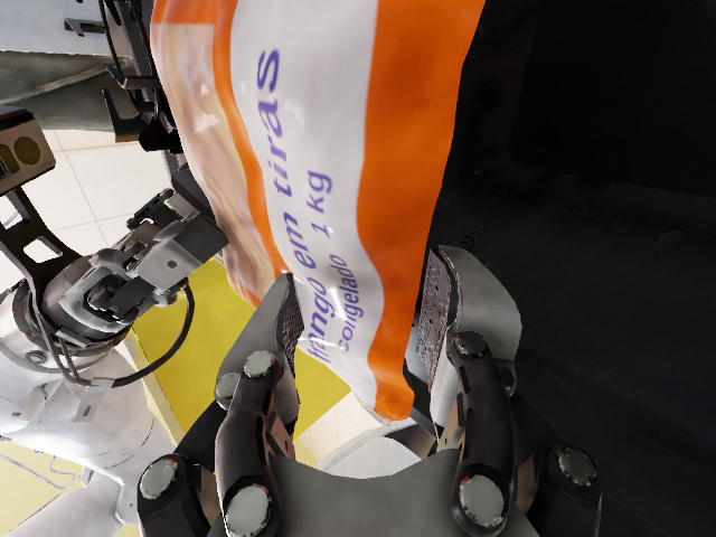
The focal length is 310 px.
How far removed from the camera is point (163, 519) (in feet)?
0.212

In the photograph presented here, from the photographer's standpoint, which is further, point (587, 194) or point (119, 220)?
point (119, 220)

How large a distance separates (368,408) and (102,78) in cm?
52.4

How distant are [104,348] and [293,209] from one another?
0.762 ft

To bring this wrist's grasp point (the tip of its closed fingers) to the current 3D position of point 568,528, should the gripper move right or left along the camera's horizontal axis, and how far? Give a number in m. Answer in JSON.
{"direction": "right", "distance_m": 0.041}

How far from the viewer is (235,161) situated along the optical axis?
5.02 inches

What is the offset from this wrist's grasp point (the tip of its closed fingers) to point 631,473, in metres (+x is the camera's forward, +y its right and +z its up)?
(0.018, 0.133, -0.099)

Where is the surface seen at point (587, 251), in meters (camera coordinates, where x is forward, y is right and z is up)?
(0.200, 0.149, 0.011)

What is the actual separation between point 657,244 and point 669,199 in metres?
0.026

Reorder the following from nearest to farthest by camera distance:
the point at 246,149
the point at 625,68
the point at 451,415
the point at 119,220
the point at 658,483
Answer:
the point at 451,415 → the point at 246,149 → the point at 658,483 → the point at 625,68 → the point at 119,220

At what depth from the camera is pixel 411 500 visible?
0.061m

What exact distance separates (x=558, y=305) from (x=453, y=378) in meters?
0.135

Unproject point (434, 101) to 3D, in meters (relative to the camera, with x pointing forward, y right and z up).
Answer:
(0.072, 0.018, 0.039)

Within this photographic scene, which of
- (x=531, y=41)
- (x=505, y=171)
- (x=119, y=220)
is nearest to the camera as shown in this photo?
(x=531, y=41)

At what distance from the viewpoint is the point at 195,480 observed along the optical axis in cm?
7.4

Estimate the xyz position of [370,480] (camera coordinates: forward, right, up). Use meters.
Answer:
(0.063, 0.003, -0.043)

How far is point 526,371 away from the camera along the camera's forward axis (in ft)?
0.565

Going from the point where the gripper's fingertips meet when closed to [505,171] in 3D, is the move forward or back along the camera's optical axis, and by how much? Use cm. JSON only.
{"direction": "forward", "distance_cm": 10.2}

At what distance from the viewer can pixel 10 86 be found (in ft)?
1.081

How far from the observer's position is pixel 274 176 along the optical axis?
0.360 ft

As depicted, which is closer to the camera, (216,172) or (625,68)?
(216,172)

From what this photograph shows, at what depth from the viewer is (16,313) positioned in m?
0.205

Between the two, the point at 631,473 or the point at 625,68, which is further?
the point at 625,68

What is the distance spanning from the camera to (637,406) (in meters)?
0.141

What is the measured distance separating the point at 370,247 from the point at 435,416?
0.061 m

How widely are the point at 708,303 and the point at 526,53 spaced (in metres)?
0.179

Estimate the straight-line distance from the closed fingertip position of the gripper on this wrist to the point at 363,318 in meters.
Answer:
0.022
